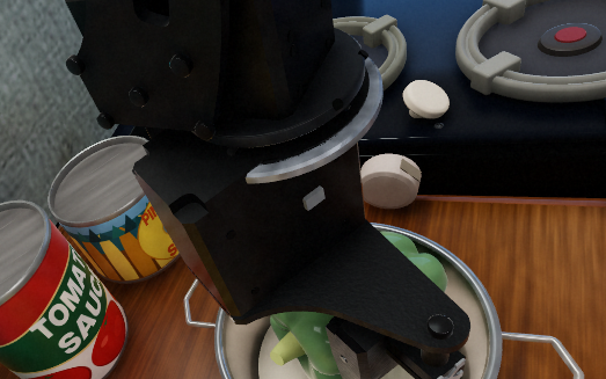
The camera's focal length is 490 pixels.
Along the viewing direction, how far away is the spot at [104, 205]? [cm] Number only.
24.0
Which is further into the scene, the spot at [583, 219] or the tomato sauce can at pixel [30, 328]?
spot at [583, 219]
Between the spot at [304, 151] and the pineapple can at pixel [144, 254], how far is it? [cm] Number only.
17.6
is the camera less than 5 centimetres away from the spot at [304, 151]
No
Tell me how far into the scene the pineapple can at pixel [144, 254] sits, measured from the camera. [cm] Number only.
25.3
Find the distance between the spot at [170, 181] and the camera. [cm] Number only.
10.5
